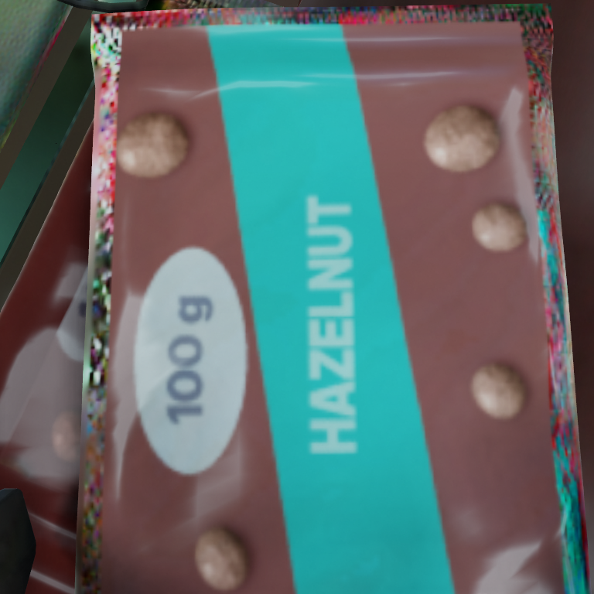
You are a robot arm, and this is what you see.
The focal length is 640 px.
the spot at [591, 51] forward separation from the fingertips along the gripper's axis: 20.5 centimetres
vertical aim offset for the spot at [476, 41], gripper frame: 7.1 centimetres up
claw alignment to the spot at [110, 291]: 3.6 centimetres to the left, 3.3 centimetres up
